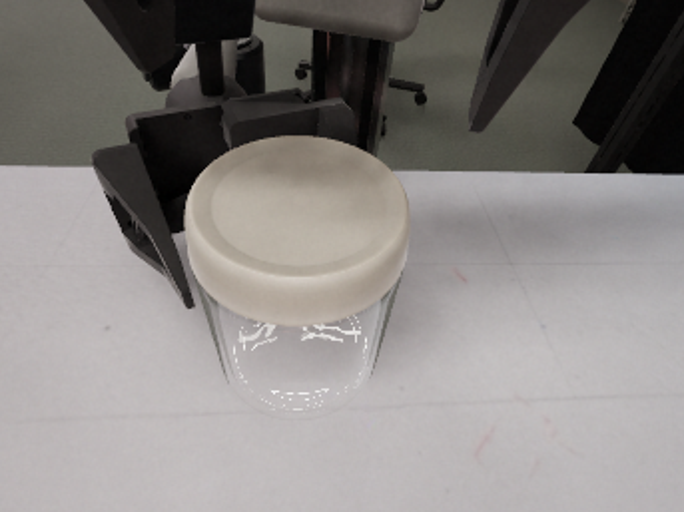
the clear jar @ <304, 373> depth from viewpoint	6 inches
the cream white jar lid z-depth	6 inches
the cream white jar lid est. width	3 inches
